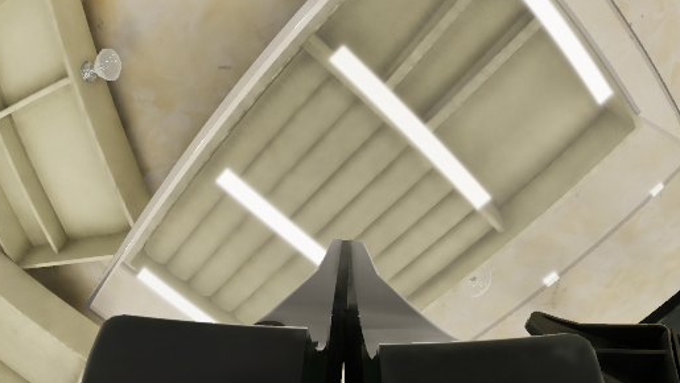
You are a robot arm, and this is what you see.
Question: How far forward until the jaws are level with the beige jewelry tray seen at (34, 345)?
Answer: About 0.7cm, forward only.

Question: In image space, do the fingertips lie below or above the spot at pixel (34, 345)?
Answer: In the picture, the fingertips are above the spot at pixel (34, 345).

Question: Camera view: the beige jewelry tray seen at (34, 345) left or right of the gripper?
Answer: left

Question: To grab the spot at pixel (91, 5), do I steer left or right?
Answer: Looks like left.

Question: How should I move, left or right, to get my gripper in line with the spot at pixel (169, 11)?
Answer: My answer: left.

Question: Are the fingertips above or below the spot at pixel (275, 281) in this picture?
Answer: In the picture, the fingertips are above the spot at pixel (275, 281).

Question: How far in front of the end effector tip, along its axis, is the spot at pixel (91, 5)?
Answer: 13.5cm from the fingertips.

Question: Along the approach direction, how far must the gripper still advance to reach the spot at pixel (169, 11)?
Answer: About 13.0cm along the axis.

